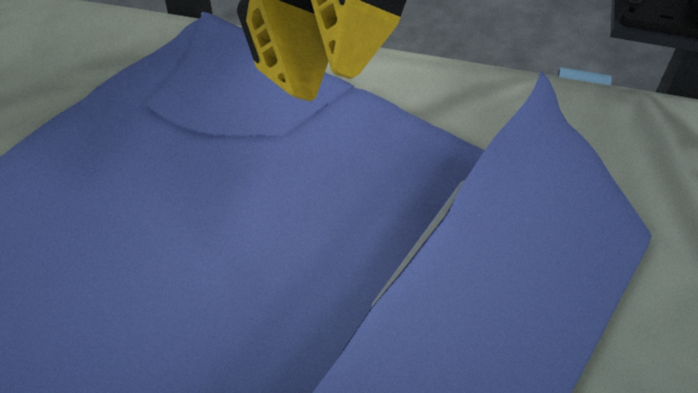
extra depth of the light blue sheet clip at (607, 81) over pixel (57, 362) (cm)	21
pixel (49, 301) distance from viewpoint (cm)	48
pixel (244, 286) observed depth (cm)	50
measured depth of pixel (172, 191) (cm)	55
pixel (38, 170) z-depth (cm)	57
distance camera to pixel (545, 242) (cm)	46
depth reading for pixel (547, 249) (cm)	46
